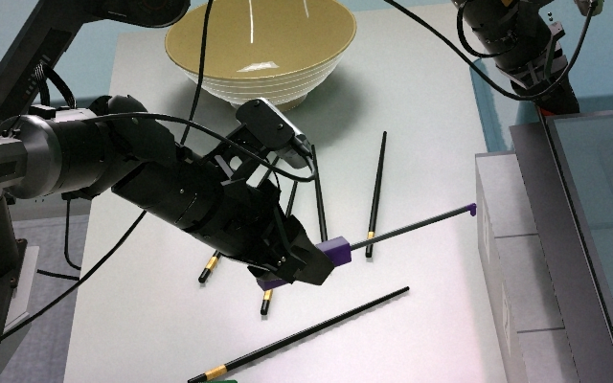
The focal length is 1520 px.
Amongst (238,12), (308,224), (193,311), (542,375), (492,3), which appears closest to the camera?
(542,375)

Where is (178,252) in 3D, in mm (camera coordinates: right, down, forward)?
(-129, 61, 1538)

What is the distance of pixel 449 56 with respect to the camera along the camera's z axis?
6.011 ft

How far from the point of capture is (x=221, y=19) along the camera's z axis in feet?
5.996

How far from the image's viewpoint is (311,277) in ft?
4.080

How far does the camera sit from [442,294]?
144.1 centimetres

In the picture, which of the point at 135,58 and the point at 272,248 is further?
the point at 135,58

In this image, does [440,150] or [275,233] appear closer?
[275,233]

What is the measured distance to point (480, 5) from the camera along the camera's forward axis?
1.349 metres

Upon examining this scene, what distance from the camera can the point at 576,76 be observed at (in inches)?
62.25

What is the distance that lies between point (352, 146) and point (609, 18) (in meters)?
0.315

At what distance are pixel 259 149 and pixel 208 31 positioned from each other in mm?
708

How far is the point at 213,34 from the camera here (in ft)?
5.967

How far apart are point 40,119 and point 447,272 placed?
0.551m

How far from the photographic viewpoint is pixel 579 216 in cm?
127.5

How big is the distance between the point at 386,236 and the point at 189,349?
0.239 meters

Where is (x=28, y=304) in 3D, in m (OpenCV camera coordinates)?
(-0.274, 0.111, 1.499)
